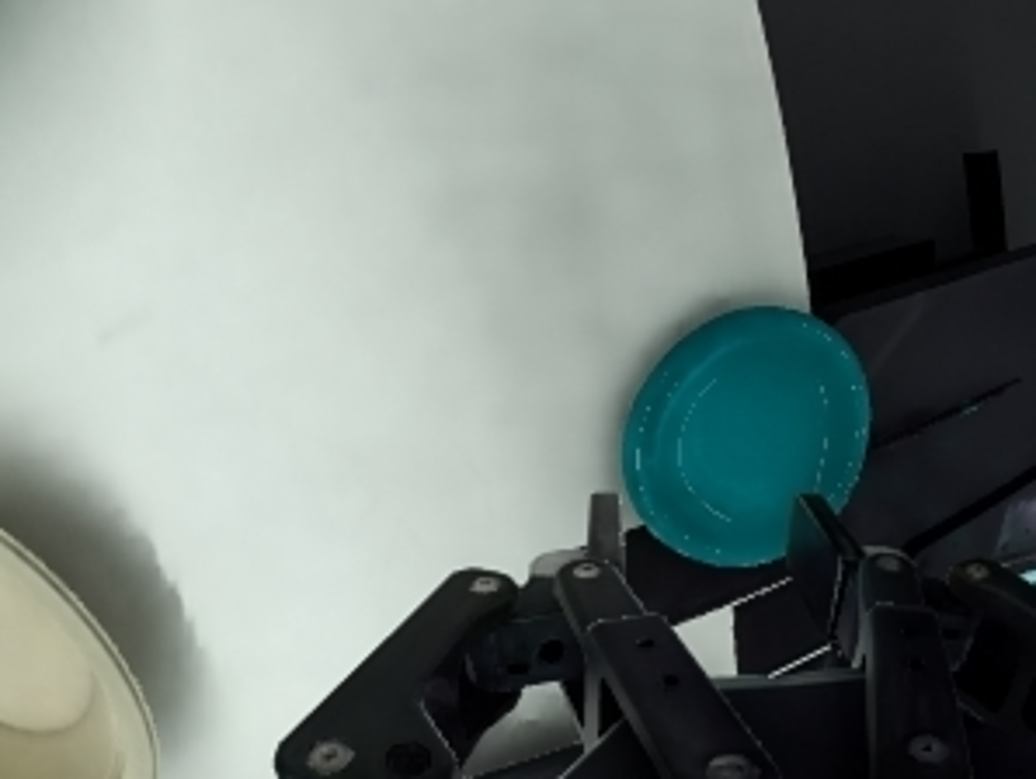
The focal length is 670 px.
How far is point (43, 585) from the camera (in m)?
0.14
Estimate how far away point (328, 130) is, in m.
0.17
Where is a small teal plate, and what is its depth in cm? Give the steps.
Location: (724, 506)
Endpoints: (653, 532), (844, 340)
Size in the image = √((844 − 653)² + (532 − 340)²) = 271 px
Actual size ≈ 9.5 cm
Distance = focal length × actual size / size in the image = 670 × 9.5 / 271 = 23.5 cm
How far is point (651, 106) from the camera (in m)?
0.20
